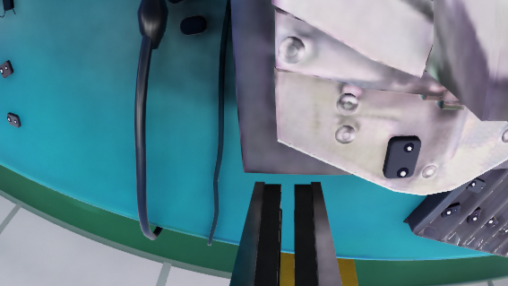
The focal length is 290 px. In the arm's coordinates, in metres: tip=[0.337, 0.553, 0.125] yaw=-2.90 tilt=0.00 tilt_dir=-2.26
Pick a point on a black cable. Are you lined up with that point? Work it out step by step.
Black cable: at (148, 22)
Spot straight below the gripper: (289, 124)
Error right in the picture ≈ -0.070 m
Error up in the picture ≈ 0.079 m
Picture right, in the arm's axes = (cos(yaw), sin(yaw)) = (cos(-2.90), sin(-2.90)) = (-0.971, -0.239)
Picture up, in the arm's axes = (-sin(yaw), cos(yaw)) = (0.239, -0.971)
Move = error right × picture right + error up × picture up = -0.070 × (-0.971, -0.239) + 0.079 × (0.239, -0.971) = (0.087, -0.060) m
New position = tip + move = (0.337, 0.553) + (0.087, -0.060) = (0.424, 0.493) m
Length of the move = √(0.087² + (-0.060)²) = 0.106 m
Lined up (within 0.02 m)? 0.106 ≥ 0.02, so no
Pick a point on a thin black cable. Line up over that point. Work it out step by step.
Thin black cable: at (227, 25)
Spot straight below the gripper: (289, 124)
Error right in the picture ≈ -0.035 m
Error up in the picture ≈ 0.069 m
Picture right, in the arm's axes = (cos(yaw), sin(yaw)) = (cos(-2.90), sin(-2.90)) = (-0.971, -0.239)
Picture up, in the arm's axes = (-sin(yaw), cos(yaw)) = (0.239, -0.971)
Move = error right × picture right + error up × picture up = -0.035 × (-0.971, -0.239) + 0.069 × (0.239, -0.971) = (0.050, -0.059) m
New position = tip + move = (0.337, 0.553) + (0.050, -0.059) = (0.387, 0.494) m
Length of the move = √(0.050² + (-0.059)²) = 0.077 m
Lined up already (within 0.02 m)? 0.077 ≥ 0.02, so no
